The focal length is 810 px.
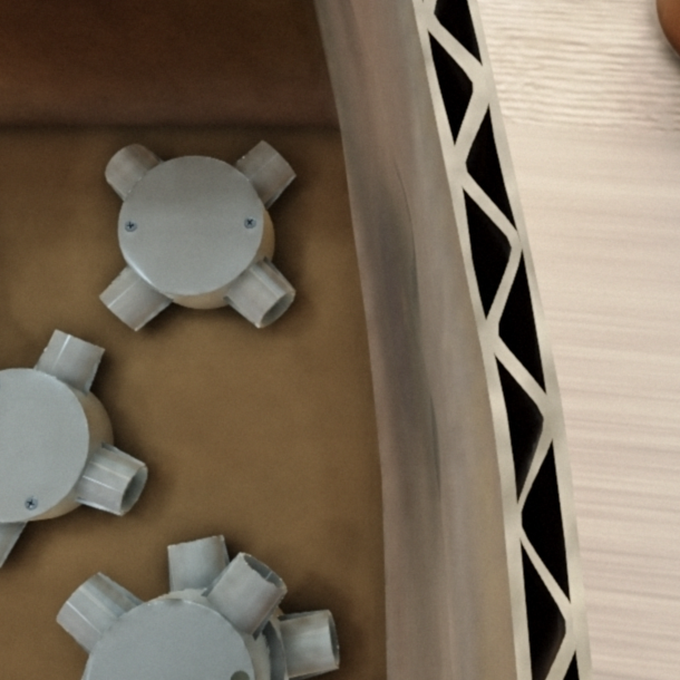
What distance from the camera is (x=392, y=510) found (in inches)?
10.76

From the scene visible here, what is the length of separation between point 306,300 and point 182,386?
67 millimetres

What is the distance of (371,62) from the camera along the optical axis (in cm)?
14.6

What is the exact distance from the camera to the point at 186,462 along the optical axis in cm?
36.7

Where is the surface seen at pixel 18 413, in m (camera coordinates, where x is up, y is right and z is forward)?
(-0.030, -0.131, 0.348)

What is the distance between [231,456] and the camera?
1.197ft

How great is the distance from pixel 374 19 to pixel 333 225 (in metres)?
0.26

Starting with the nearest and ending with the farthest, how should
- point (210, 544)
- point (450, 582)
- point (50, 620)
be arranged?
point (450, 582) < point (210, 544) < point (50, 620)

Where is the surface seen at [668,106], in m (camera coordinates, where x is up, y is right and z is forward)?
(0.113, 0.159, 0.380)

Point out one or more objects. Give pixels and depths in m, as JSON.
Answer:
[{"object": "junction box", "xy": [20, 428], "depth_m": 0.347}]

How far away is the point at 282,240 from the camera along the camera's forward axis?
14.95 inches

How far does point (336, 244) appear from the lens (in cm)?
37.7

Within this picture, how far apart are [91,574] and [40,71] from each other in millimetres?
213

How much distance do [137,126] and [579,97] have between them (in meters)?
0.21

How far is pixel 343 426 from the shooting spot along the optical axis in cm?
36.2

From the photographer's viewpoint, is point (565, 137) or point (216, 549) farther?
point (565, 137)

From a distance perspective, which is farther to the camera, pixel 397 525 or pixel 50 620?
pixel 50 620

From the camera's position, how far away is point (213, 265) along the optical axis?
0.35 meters
